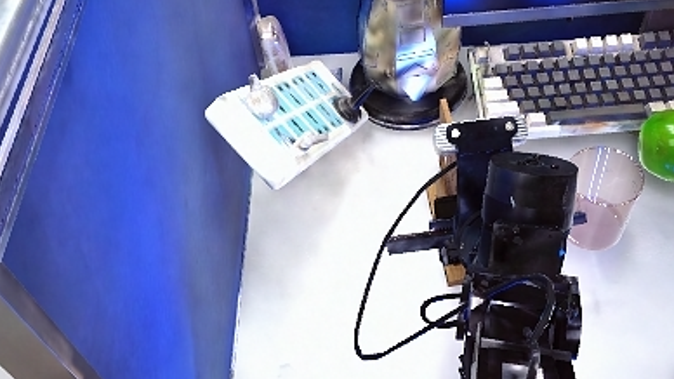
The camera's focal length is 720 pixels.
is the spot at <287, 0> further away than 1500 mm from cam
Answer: Nope.
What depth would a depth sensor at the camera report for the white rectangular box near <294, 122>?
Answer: Around 719 mm.
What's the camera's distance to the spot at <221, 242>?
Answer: Around 727 mm.
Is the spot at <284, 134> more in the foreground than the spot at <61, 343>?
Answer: Nope.
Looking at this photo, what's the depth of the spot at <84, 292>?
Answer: Around 410 mm.
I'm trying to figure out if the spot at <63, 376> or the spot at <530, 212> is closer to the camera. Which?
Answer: The spot at <63, 376>.
